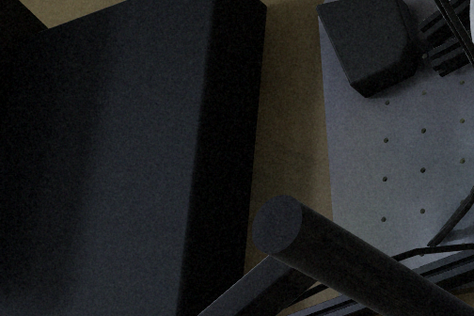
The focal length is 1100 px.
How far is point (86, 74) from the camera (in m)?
1.19
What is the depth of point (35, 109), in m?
1.21
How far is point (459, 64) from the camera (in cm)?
100.8
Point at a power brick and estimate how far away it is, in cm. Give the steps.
Position in the image: (369, 36)
Edges: (335, 54), (412, 20)
Size in the image = √((412 − 335)² + (54 − 20)²) = 84 px
Real size ≈ 8.2 cm
Distance = focal length × real size ÷ size in the image = 1100 × 8.2 ÷ 84 = 107.4 cm
